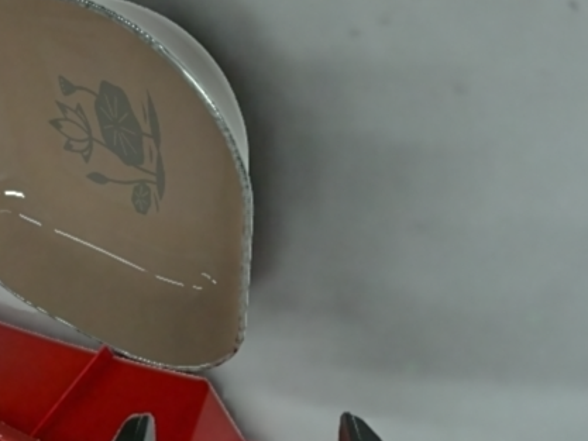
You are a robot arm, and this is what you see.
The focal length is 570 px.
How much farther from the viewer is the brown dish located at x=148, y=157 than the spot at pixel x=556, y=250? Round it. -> around 3 cm
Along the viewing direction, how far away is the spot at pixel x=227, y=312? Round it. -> around 19 cm
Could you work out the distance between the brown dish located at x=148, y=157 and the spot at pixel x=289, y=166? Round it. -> around 5 cm
